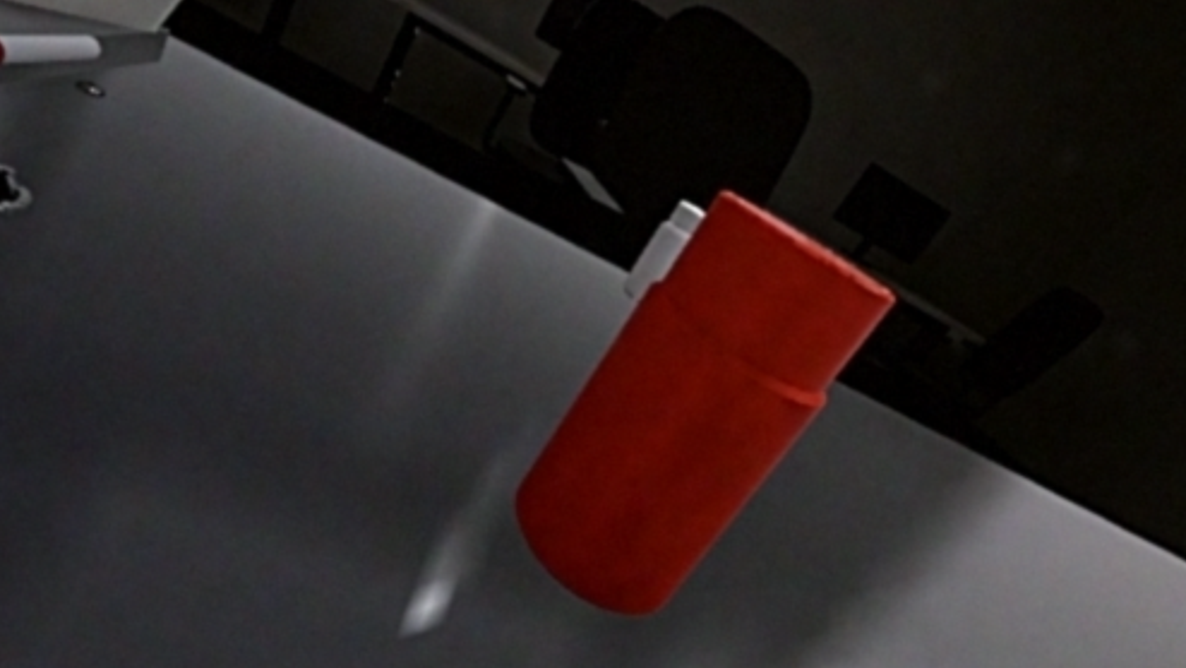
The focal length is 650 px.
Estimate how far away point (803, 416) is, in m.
0.157
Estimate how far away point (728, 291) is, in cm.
15.0
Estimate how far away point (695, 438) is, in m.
0.154
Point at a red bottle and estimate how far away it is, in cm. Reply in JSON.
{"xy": [745, 279], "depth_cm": 14.8}
